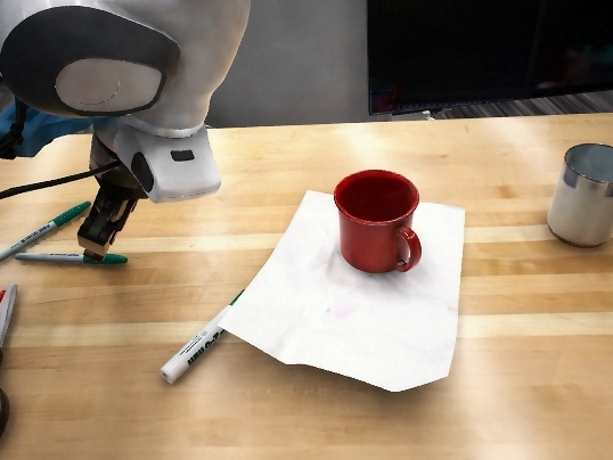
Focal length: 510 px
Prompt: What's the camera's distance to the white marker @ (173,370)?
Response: 477 millimetres

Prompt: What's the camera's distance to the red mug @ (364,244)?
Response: 535 millimetres

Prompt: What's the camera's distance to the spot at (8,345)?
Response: 531 millimetres

